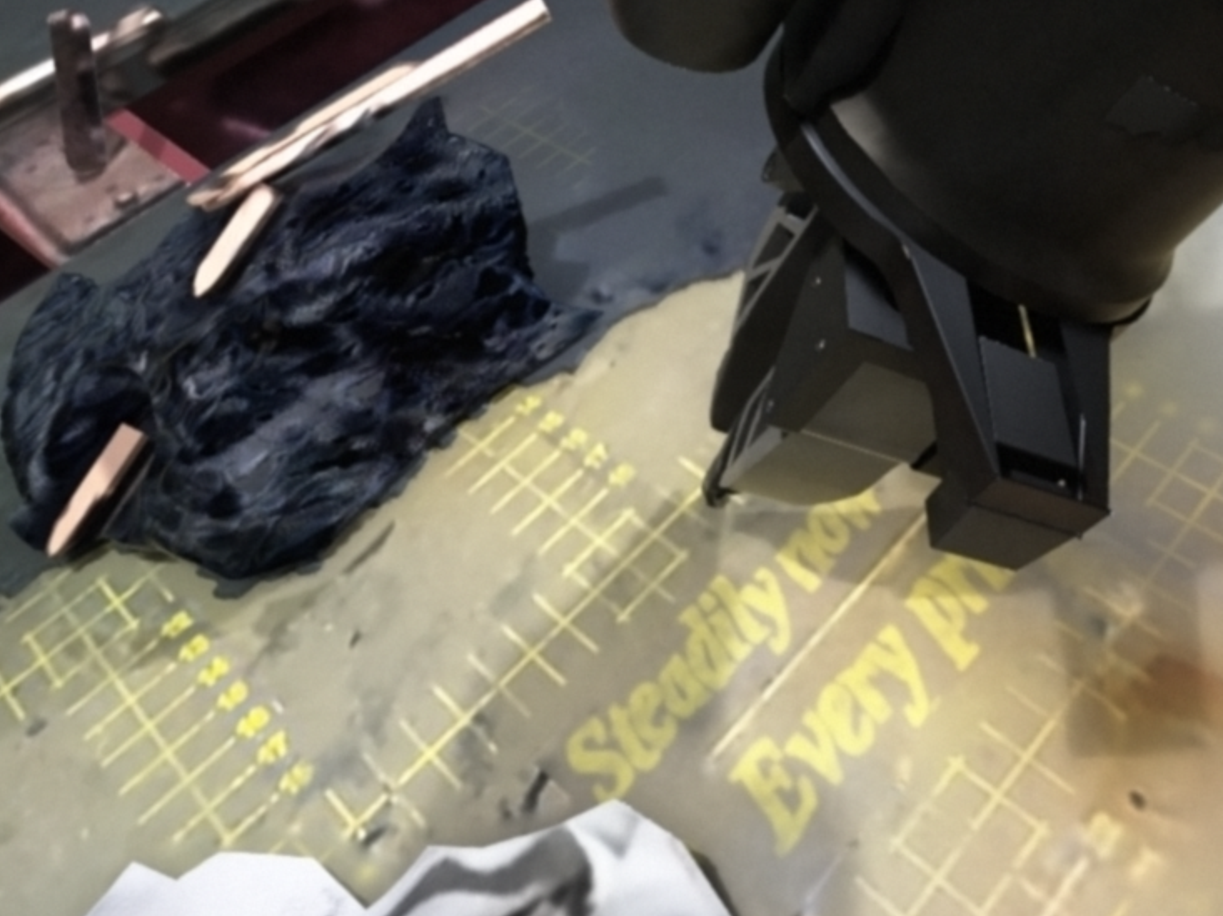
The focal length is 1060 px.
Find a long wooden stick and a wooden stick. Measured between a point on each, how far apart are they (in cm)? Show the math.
Long wooden stick: at (327, 130), depth ≈ 29.4 cm
Wooden stick: at (251, 226), depth ≈ 27.9 cm
Difference across the image ≈ 3.1 cm
Depth difference = 29.4 − 27.9 = 1.5 cm
Straight-line distance = √(difference across the image² + depth difference²) = √(3.1² + 1.5²) = 3.4 cm
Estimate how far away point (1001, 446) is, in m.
0.15
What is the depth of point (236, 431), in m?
0.25
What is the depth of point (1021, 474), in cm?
15.2
